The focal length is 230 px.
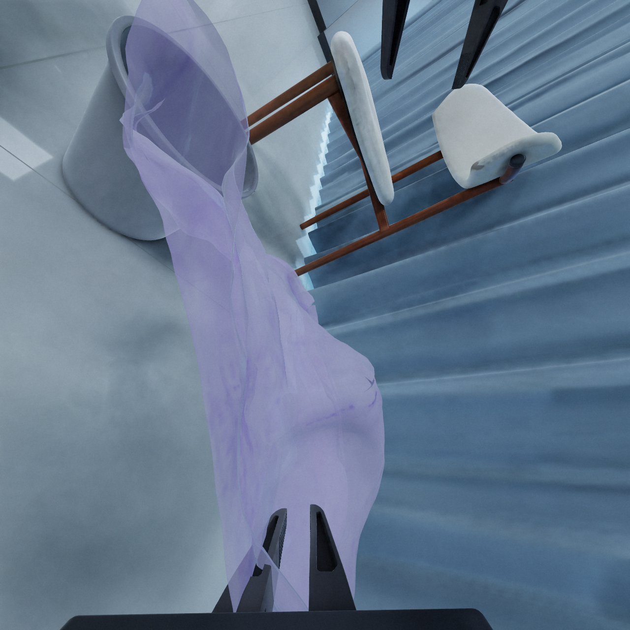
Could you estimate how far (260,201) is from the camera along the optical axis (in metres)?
0.871

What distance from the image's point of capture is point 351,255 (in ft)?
2.960

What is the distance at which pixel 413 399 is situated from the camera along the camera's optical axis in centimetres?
48.5

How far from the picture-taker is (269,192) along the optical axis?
3.111 ft

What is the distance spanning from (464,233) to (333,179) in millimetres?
933

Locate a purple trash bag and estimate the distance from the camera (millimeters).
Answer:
(261,359), 113 millimeters

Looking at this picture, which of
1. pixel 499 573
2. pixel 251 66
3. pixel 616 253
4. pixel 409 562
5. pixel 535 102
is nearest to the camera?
pixel 499 573

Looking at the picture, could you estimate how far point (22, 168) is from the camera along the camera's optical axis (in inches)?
13.43

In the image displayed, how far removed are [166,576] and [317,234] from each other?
1077 mm

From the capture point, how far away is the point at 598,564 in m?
0.299

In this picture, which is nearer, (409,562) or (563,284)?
(409,562)

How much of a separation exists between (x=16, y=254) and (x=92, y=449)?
0.286 metres

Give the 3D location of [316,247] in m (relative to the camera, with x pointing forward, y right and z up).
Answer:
(1.105, 0.006, 0.317)

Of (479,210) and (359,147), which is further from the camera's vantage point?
(479,210)

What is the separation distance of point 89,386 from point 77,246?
221 mm

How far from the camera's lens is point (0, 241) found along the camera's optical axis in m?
0.306

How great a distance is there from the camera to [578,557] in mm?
306

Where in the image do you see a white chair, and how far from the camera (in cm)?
(477,163), 52.0 cm

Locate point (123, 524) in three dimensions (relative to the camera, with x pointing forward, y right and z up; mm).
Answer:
(341, -278, -305)
